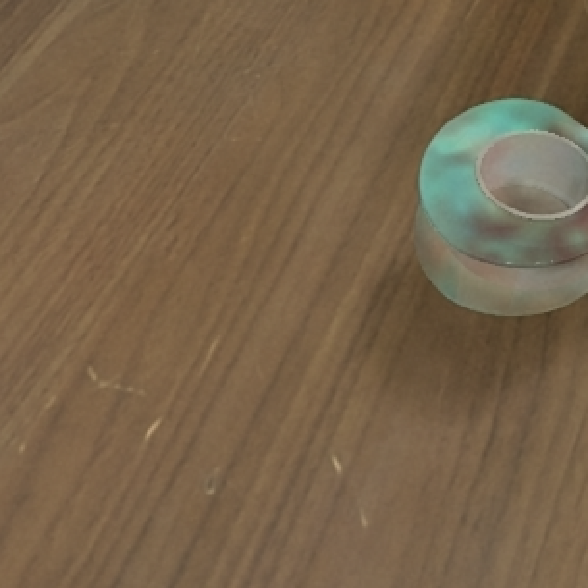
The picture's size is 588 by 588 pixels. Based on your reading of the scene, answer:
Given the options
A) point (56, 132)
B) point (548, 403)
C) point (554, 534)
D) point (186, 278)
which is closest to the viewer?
point (554, 534)

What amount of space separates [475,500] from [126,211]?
0.147m

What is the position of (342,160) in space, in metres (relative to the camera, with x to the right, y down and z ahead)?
(0.017, -0.046, 0.356)

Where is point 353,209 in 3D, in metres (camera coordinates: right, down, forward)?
(0.020, -0.028, 0.343)

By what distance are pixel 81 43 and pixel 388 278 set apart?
0.152 metres

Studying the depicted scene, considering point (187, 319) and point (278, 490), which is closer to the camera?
point (278, 490)

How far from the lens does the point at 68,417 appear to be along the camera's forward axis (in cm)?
29.1

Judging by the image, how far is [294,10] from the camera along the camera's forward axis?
15.88 inches

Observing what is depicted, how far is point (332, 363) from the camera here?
0.305 meters

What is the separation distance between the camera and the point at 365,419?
0.294 m

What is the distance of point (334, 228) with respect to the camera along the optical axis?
13.28 inches

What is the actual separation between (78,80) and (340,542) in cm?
19.9

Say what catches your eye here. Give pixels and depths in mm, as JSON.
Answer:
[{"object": "green tape dispenser", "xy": [525, 187], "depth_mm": 264}]

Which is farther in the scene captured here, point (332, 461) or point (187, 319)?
point (187, 319)

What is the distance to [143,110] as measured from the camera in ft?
1.202

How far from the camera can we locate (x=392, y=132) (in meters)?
0.366

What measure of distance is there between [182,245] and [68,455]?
0.081 metres

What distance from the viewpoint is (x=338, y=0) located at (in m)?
0.408
